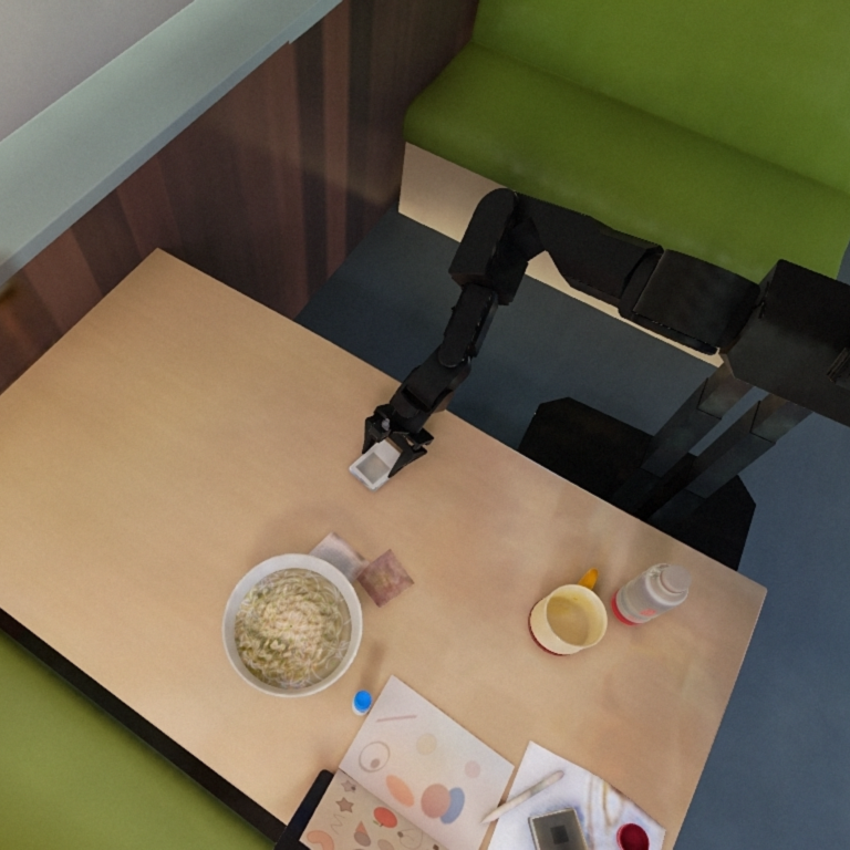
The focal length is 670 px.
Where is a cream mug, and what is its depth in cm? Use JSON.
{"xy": [580, 629], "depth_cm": 108.6}
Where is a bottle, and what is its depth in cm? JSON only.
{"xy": [629, 602], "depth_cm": 104.3}
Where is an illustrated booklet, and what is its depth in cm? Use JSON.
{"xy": [434, 766], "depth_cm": 98.9}
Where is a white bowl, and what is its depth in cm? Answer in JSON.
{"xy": [308, 632], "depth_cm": 99.7}
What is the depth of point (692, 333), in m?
0.858
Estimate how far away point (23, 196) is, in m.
1.197
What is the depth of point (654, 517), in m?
1.501
